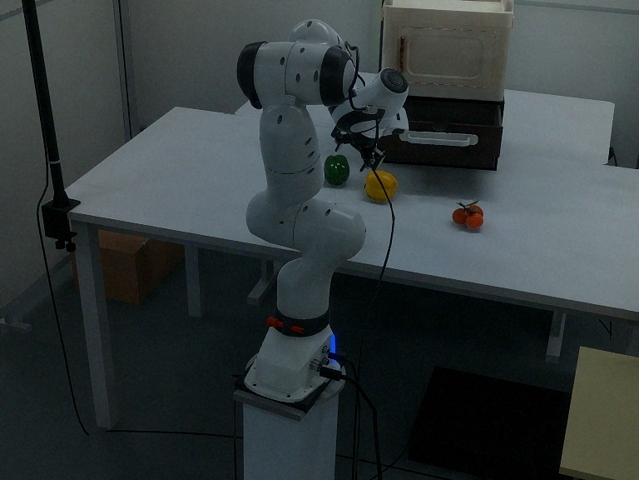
Looking through the camera, the green bell pepper at pixel (336, 162) is about 2.51 m away.
The distance from the camera to the surface at (217, 99) comes out to 3.62 m.
Between the green bell pepper at pixel (336, 162) and the surface at (38, 422), the distance is 1.22 m.
The camera sees the surface at (532, 335) at a depth of 3.25 m.
Measured from the camera, the surface at (279, 418) is 1.94 m away.
The surface at (274, 367) sits 1.88 m from the camera.
